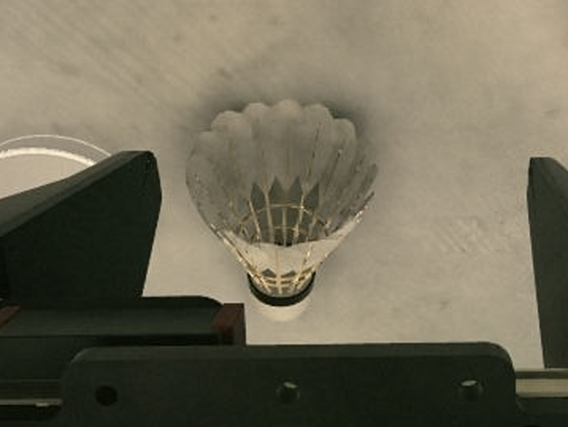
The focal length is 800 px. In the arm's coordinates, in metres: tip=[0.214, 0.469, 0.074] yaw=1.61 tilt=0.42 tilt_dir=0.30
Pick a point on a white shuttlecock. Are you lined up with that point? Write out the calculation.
White shuttlecock: at (287, 292)
Where the gripper would land: (329, 17)
Gap right in the picture ~ -0.022 m
Gap up in the picture ~ -0.102 m
Picture right, in the arm's axes = (cos(yaw), sin(yaw)) = (cos(1.61), sin(1.61)) = (-0.039, 0.999)
Picture up, in the arm's axes = (-sin(yaw), cos(yaw)) = (-0.999, -0.039)
Move = gap right * picture right + gap up * picture up = -0.022 * (-0.039, 0.999) + (-0.102) * (-0.999, -0.039) = (0.103, -0.018) m
New position = tip + move = (0.214, 0.469) + (0.103, -0.018) = (0.317, 0.451) m
Distance to move = sqrt(0.103**2 + (-0.018)**2) = 0.105 m
Lined up (within 0.02 m)? 0.105 >= 0.02, so no
